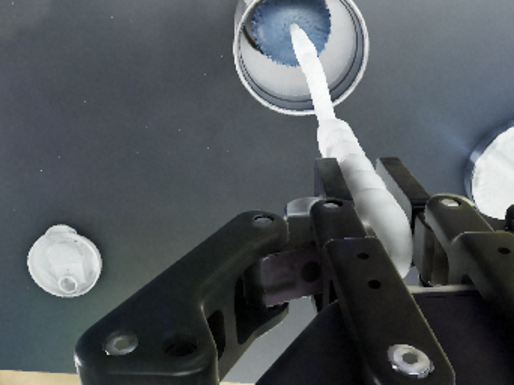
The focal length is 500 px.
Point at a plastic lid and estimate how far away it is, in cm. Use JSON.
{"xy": [59, 248], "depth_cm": 60.5}
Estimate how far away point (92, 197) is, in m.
0.593
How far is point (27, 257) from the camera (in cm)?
62.2
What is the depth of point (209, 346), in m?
0.081
